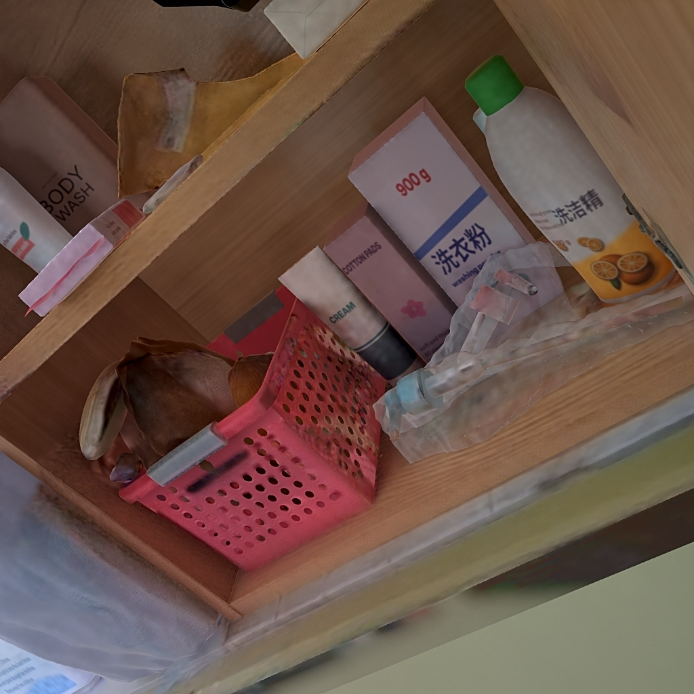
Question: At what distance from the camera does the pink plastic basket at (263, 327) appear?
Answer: 0.691 m.

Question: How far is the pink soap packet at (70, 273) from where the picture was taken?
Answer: 0.402 m.

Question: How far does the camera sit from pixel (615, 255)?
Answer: 0.456 m.

